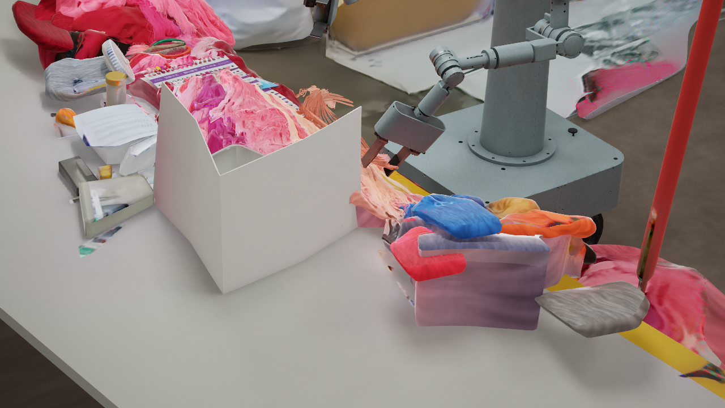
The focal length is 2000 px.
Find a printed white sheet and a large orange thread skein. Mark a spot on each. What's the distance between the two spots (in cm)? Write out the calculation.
Printed white sheet: at (121, 126), depth ≈ 503.6 cm
Large orange thread skein: at (312, 101), depth ≈ 513.9 cm
Offset in the image plane ≈ 48.3 cm
Depth offset = 513.9 - 503.6 = 10.3 cm
Total distance = √(offset in the image plane² + depth offset²) = √(48.3² + 10.3²) = 49.4 cm
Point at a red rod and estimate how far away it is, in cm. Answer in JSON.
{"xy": [647, 258], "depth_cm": 479.7}
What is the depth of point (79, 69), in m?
5.29
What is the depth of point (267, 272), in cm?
458.3
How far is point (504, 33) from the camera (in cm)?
541.2
